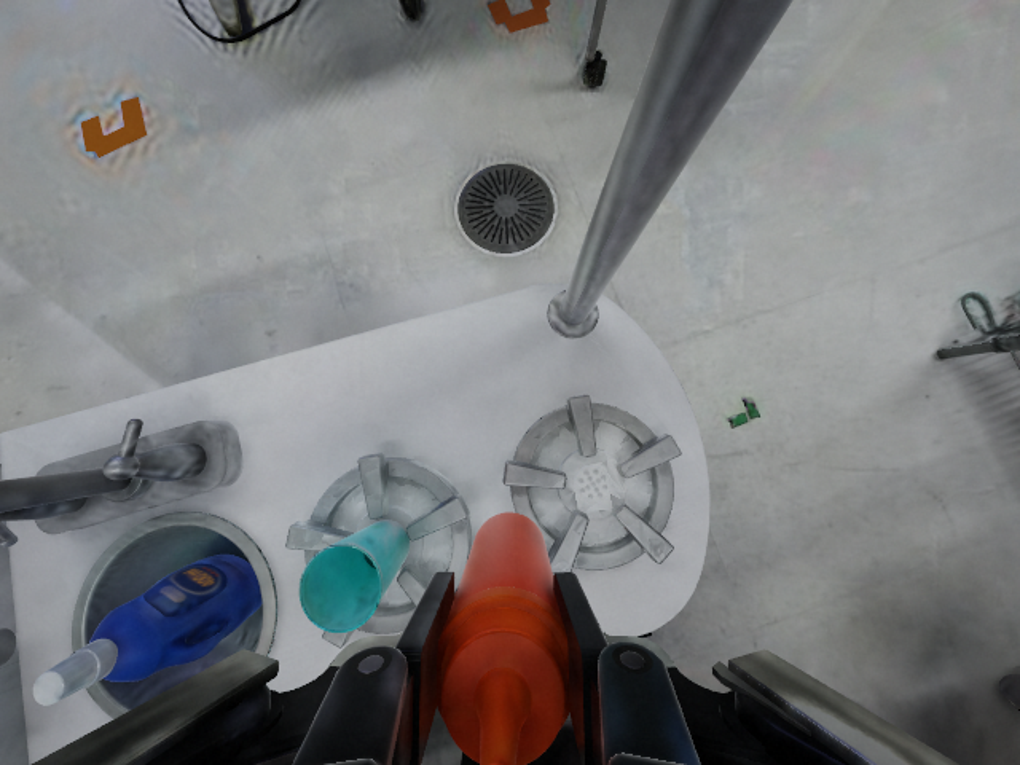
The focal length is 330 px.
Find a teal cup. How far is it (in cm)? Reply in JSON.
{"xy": [368, 569], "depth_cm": 25.2}
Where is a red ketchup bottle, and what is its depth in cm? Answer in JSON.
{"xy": [483, 674], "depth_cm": 7.2}
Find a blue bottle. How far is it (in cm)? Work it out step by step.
Pixel: (169, 639)
Opposite edges: (157, 581), (196, 659)
Size in pixels = sqrt((196 - 157)**2 + (659 - 581)**2) = 87 px
Real size ~ 6.8 cm
Depth = focal length * real size / size in pixels = 330 * 6.8 / 87 = 25.8 cm
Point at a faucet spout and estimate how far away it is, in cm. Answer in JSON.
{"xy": [42, 491], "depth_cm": 21.0}
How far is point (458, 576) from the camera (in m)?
0.26
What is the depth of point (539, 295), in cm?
29.5
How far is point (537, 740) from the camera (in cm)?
7.0
